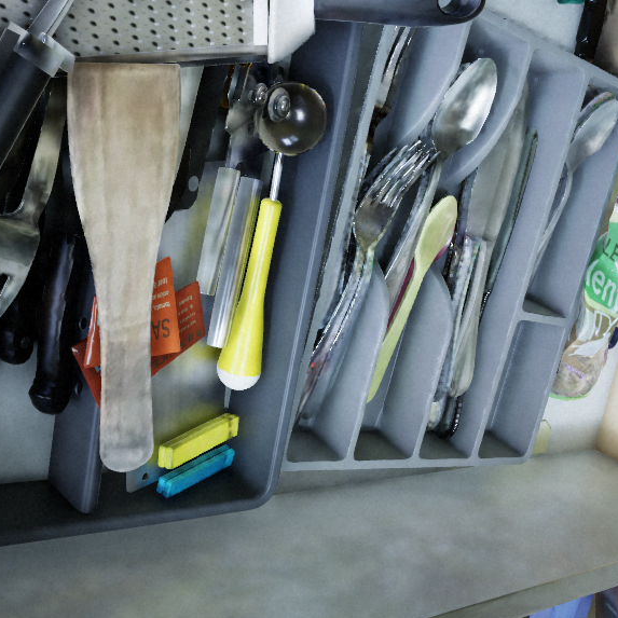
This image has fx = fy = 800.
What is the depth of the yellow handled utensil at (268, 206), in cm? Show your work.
Physical span ~ 17.8 cm
Edge pixels: (224, 383), (299, 82)
Span in the image = sqrt((299 - 224)**2 + (383 - 82)**2) = 310 px
Depth = focal length * physical span / span in the image = 800 * 17.8 / 310 = 45.9 cm
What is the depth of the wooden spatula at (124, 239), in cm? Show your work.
Physical span ~ 20.6 cm
Edge pixels: (124, 63), (124, 472)
Span in the image = 472 - 63 = 409 px
Depth = focal length * physical span / span in the image = 800 * 20.6 / 409 = 40.3 cm
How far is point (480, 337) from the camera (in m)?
0.606
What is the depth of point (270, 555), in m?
0.472
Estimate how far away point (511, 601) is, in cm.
48.4
